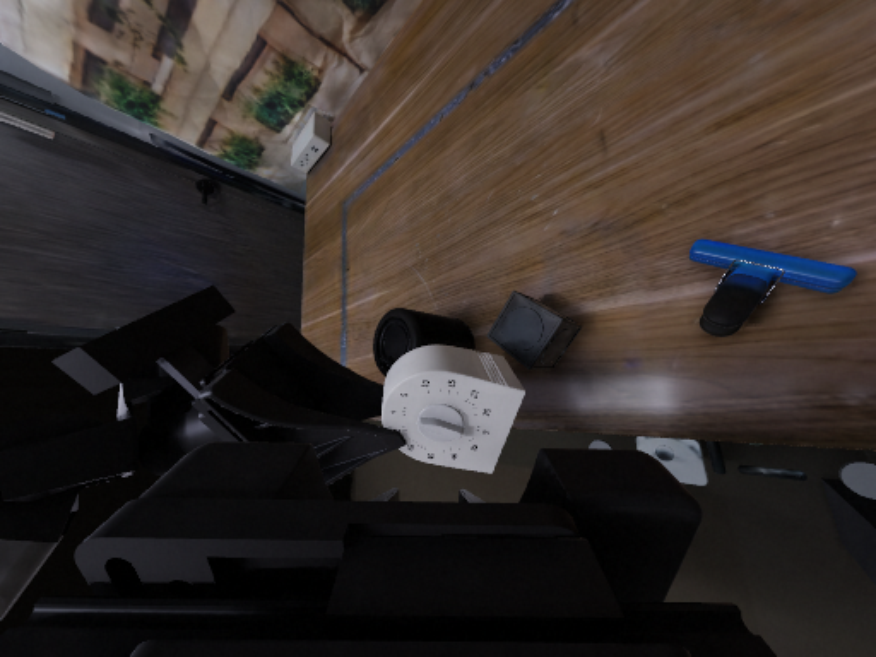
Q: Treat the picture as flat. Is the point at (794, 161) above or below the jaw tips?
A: Above.
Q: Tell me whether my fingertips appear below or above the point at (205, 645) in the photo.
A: Above.
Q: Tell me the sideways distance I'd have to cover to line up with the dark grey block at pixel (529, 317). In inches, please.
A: Right 3.5in.
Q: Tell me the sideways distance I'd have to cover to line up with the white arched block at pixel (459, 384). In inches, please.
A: Right 0.7in.
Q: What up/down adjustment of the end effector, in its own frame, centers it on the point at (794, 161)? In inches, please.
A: Up 6.7in.
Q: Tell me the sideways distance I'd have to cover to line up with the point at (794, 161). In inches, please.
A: Right 9.8in.
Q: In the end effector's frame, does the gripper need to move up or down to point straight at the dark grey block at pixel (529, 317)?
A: Up.
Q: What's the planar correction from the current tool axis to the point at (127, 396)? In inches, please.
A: Left 8.7in, up 0.5in.
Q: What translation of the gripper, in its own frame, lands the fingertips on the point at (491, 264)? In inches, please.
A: Right 2.9in, up 3.3in, forward 10.0in.
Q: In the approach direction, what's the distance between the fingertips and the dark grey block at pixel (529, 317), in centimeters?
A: 13.7cm.
